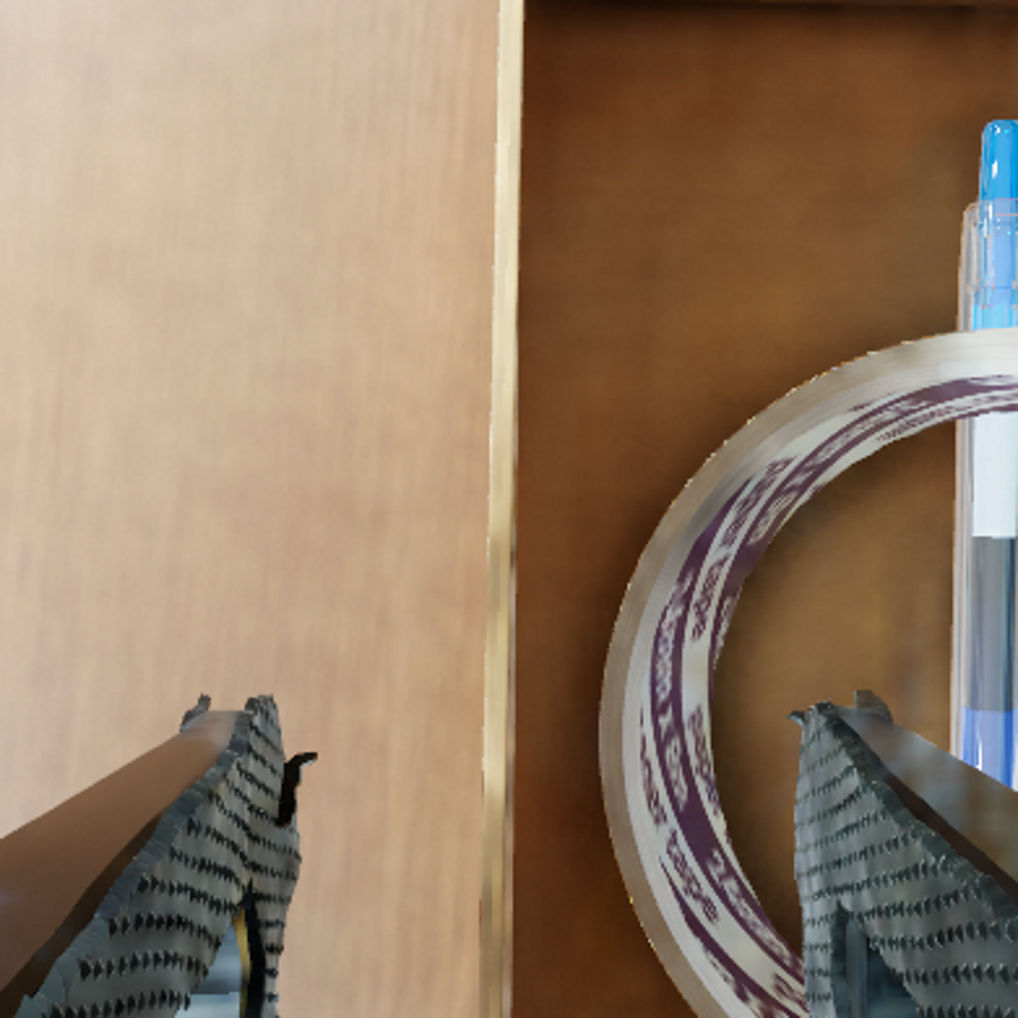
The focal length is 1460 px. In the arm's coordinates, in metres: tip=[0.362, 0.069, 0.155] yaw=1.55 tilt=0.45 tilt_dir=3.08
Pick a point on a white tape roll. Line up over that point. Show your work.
White tape roll: at (665, 834)
Going straight down, the gripper lands at: (534, 654)
Gap right in the image ~ 0.015 m
Gap up in the image ~ -0.020 m
Image right, in the arm's axes = (cos(yaw), sin(yaw)) = (cos(1.55), sin(1.55)) = (0.021, 1.000)
Image up, in the arm's axes = (-sin(yaw), cos(yaw)) = (-1.000, 0.021)
Move = gap right * image right + gap up * image up = 0.015 * (0.021, 1.000) + (-0.020) * (-1.000, 0.021) = (0.020, 0.015) m
Goal = tip + move = (0.362, 0.069) + (0.020, 0.015) = (0.382, 0.084) m
Length of the move = sqrt(0.020**2 + 0.015**2) = 0.025 m
Lined up before the move (within 0.02 m)? 0.025 >= 0.02, so no
